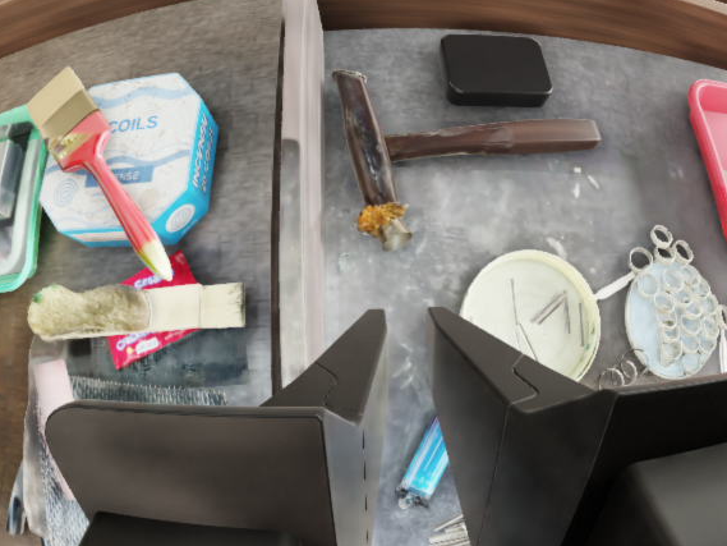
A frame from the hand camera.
[request] how far apart the hammer at pixel (x=493, y=138) and the round shallow container at pixel (x=533, y=269)
Measure in inches.
[reply] 4.1
[request] does the round shallow container at pixel (x=533, y=269) exceed 9 inches in distance from the camera
[reply] Yes.
[request] Which lies at the greater depth: the black case at pixel (x=474, y=62) or the red snack packet at pixel (x=147, y=342)?
[reply] black case
[request] What is the direct line distance between the black case at pixel (x=474, y=62) and the red snack packet at pixel (x=147, y=342)? Measure in inches.
[reply] 13.1
[request] Range to the hammer at pixel (x=493, y=138)? Measure in inches.
[reply] 13.2
[request] camera to pixel (x=316, y=77) distance pls
Measure in inches.
[reply] 13.1
[request] Which sits closer to the camera, pixel (x=122, y=7) or pixel (x=263, y=343), in this frame?
[reply] pixel (x=263, y=343)
[request] i need the depth for pixel (x=667, y=330)
Measure in inches.
[reply] 12.2
